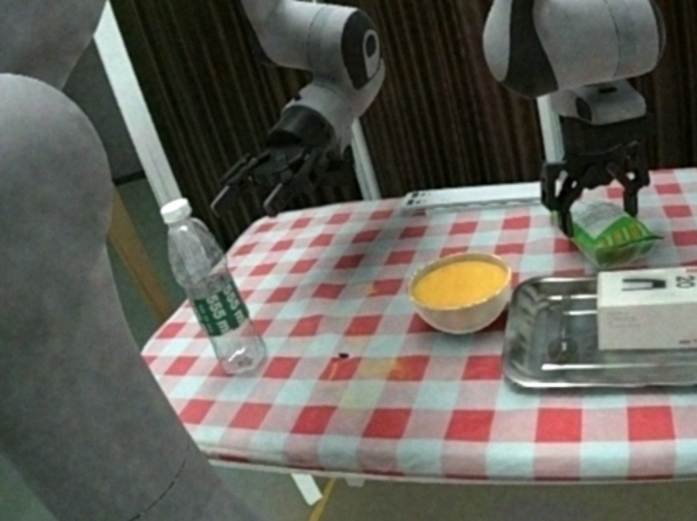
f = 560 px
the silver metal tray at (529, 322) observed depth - 56.9 cm
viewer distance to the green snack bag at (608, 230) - 62.2 cm
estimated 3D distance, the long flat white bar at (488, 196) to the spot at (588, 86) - 32.6 cm
